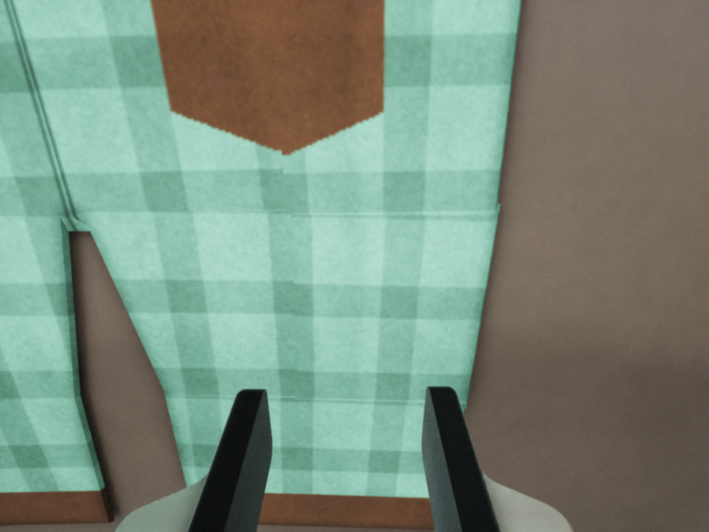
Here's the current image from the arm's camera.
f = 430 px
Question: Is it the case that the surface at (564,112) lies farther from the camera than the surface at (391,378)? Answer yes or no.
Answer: no

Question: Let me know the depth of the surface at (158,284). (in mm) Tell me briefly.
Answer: The depth is 160 mm.

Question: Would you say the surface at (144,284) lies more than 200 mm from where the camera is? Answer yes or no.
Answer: no

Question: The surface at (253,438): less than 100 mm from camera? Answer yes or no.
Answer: yes

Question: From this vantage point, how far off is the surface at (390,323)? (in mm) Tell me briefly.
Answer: The camera is 167 mm from the surface at (390,323).

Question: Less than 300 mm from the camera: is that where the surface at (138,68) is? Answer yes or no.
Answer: yes

